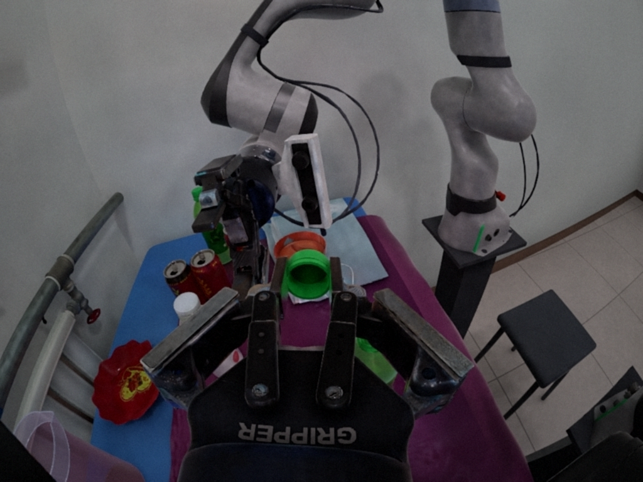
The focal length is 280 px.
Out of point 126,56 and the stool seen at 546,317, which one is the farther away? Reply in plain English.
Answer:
The stool seen at 546,317 is more distant.
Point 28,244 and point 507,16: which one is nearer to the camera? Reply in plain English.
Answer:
Point 28,244 sits closer.
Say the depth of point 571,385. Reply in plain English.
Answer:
Its depth is about 81.1 centimetres.
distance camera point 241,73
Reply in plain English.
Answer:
I'd say 33.5 centimetres.
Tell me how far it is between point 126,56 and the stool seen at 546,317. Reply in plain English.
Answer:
Roughly 149.3 centimetres in a straight line.
